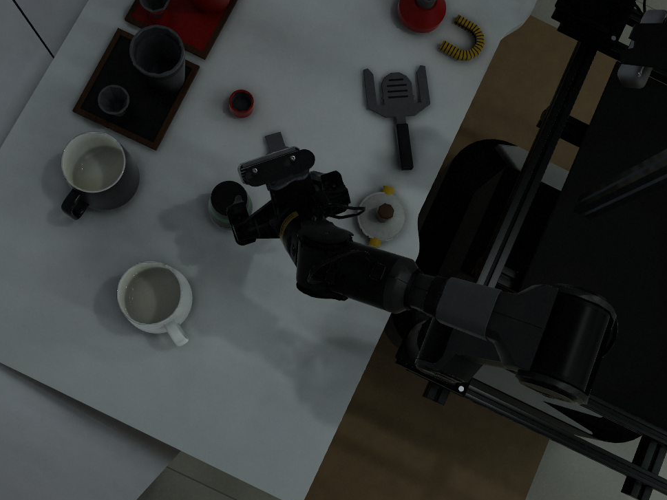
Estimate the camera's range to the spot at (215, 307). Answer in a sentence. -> From the lens, the spot at (215, 307) is about 1042 millimeters away.
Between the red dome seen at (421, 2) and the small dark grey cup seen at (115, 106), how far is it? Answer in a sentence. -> The real-world distance between the small dark grey cup seen at (115, 106) and the red dome seen at (421, 2) is approximately 459 millimeters.
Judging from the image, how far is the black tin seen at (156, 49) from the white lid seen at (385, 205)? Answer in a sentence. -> Between the black tin seen at (156, 49) and the white lid seen at (385, 205), the distance is 386 millimeters.
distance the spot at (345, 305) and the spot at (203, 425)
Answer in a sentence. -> In the real scene, the spot at (345, 305) and the spot at (203, 425) are separated by 255 millimeters, point to point.
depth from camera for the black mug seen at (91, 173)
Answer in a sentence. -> The image puts the black mug seen at (91, 173) at a depth of 1048 millimeters.
